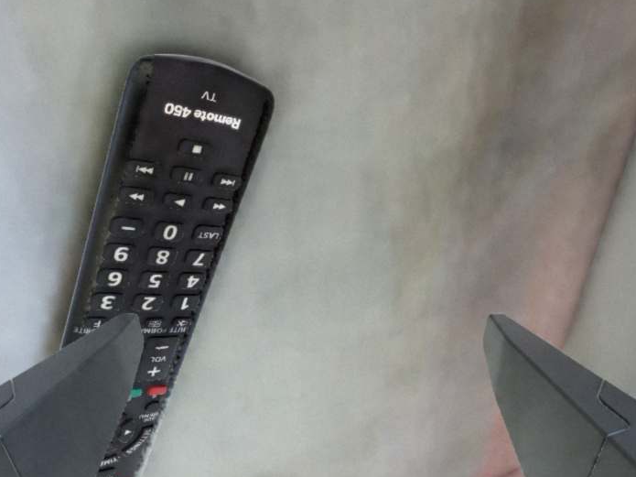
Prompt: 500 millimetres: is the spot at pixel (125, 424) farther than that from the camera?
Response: No.

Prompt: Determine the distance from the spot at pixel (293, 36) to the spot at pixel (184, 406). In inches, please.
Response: 7 inches.

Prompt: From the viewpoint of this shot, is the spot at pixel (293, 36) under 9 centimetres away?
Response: No.

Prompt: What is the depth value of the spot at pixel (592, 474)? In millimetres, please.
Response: 97 millimetres.

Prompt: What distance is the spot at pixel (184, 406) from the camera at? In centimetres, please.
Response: 30 centimetres.

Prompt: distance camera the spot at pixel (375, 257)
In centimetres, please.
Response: 30 centimetres.

